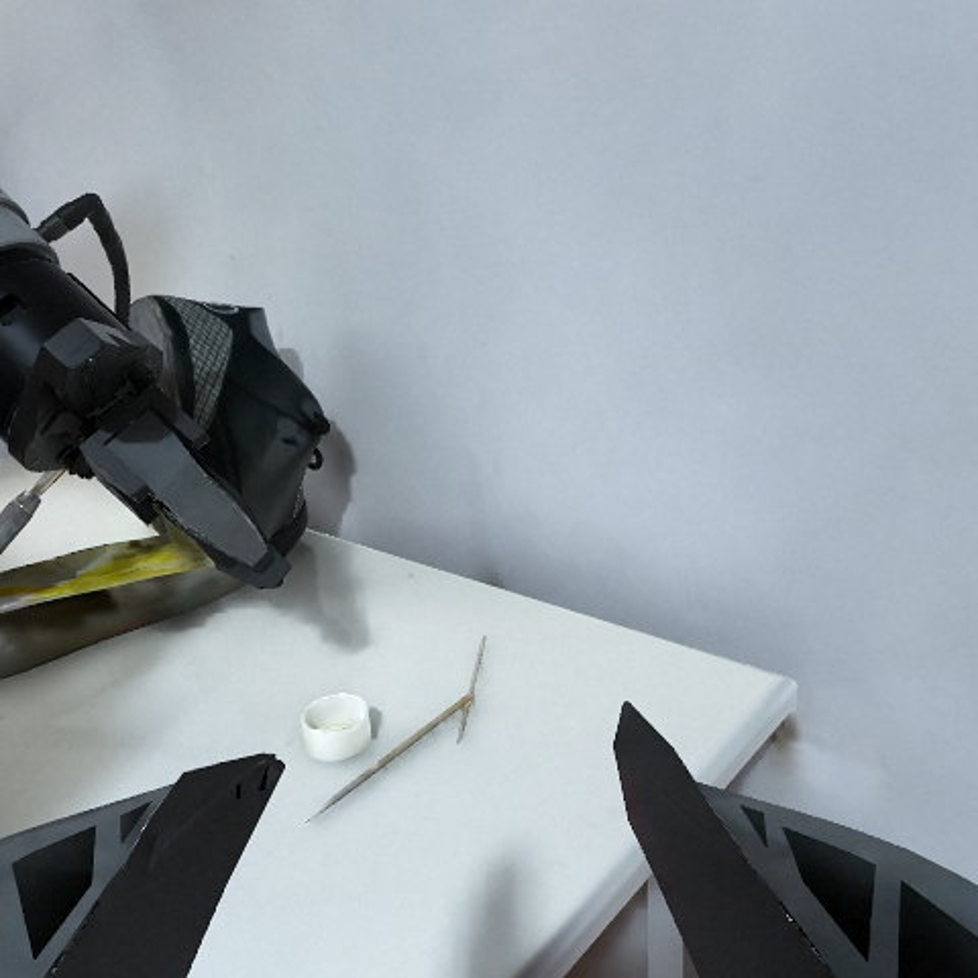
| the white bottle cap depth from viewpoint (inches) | 14 |
